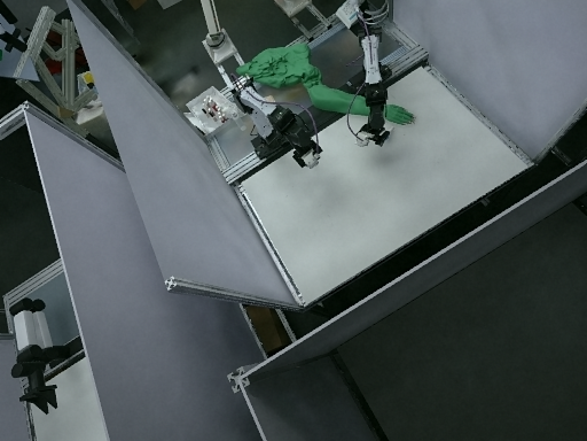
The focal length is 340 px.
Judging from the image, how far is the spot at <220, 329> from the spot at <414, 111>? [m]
1.32 m
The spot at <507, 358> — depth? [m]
1.24 m
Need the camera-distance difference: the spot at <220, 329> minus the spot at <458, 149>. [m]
-0.30 m
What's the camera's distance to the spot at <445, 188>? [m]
1.49 m
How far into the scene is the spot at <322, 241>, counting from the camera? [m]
1.55 m
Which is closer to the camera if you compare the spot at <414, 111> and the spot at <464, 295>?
the spot at <464, 295>
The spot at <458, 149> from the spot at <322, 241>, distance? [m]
0.74 m
